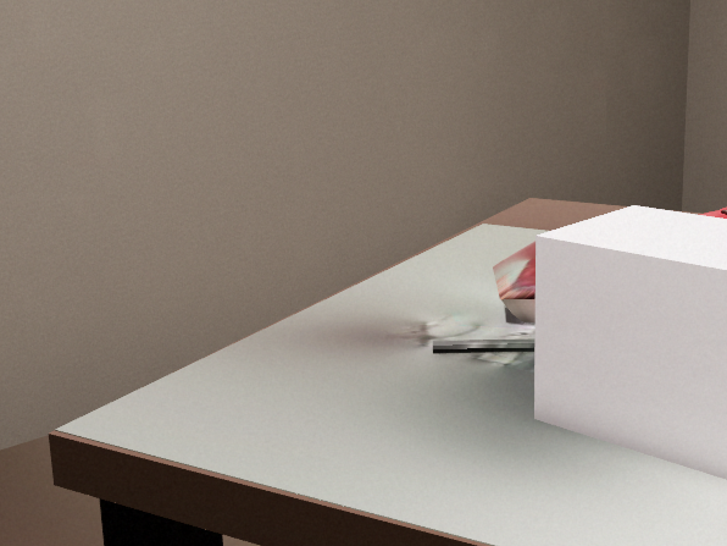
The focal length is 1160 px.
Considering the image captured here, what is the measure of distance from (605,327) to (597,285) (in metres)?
0.021

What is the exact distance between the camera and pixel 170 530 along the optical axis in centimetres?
60.0

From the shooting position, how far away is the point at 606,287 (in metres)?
0.562

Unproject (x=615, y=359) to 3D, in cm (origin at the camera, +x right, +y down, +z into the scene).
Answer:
(12.3, 4.2, 56.7)

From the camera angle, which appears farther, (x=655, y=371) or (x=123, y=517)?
(x=123, y=517)

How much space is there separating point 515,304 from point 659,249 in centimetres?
21.7

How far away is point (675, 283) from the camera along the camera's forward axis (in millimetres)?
534

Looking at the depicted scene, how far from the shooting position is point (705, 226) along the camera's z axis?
1.946 ft

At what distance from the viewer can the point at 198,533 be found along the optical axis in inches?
24.37

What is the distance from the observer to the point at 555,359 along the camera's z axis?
0.594 metres

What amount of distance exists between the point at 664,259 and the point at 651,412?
0.077 metres

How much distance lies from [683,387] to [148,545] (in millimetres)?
283

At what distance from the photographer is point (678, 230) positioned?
1.927 ft

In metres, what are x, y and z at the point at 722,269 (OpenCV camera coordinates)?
(0.160, -0.002, 0.515)

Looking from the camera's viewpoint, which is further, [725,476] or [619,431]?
[619,431]

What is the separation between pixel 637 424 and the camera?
56.6 centimetres

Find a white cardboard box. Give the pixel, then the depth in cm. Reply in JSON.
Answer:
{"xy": [643, 303], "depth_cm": 54.9}
